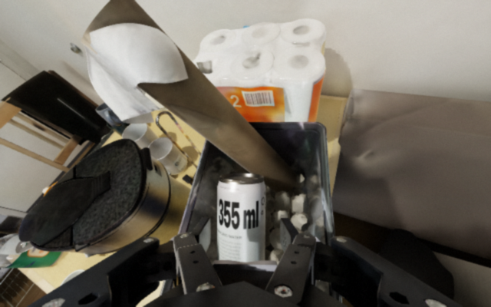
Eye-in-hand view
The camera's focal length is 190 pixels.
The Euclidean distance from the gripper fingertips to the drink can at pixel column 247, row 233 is 4.3 cm.
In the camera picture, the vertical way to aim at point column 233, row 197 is up.
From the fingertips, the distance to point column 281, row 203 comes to 10.8 cm.
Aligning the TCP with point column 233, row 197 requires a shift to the left.
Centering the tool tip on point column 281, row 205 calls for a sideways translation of 5.1 cm right.
